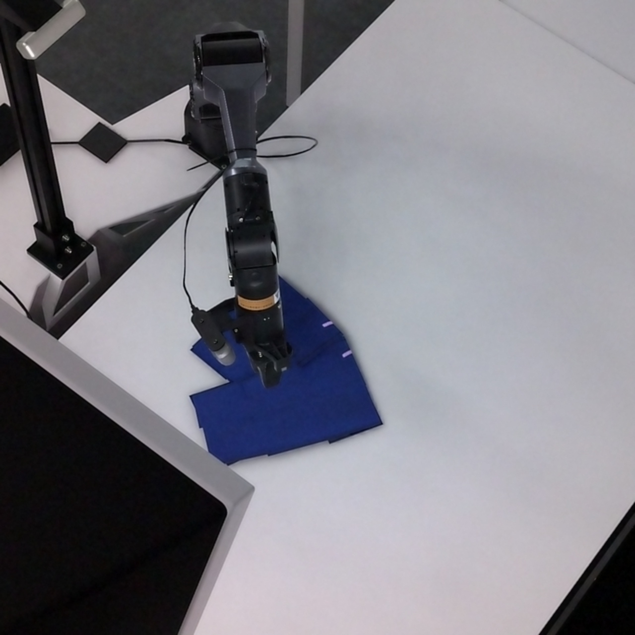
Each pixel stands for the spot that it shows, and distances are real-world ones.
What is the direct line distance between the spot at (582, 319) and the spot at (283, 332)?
0.51 m

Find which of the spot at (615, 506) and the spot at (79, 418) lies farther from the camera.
the spot at (615, 506)

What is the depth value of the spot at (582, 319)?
2.14 m

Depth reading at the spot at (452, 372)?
2.09 m

